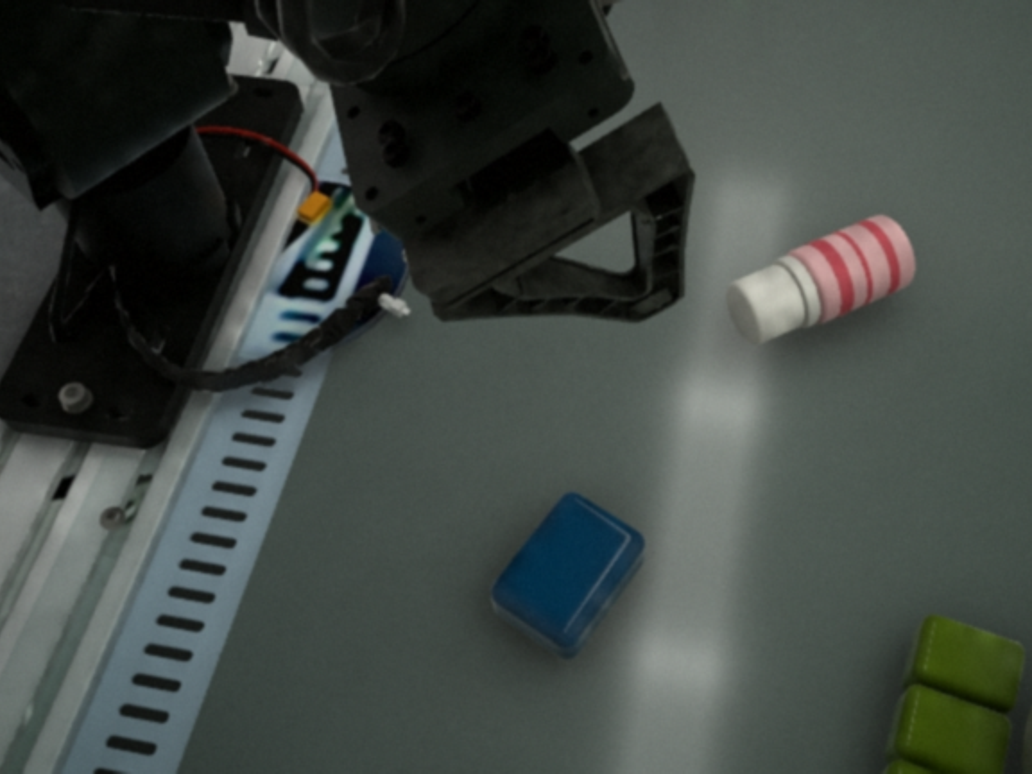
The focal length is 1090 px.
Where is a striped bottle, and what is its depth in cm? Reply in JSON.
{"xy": [850, 262], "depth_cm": 43.1}
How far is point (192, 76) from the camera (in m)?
0.38
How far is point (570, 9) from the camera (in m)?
0.23
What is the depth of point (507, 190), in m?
0.25
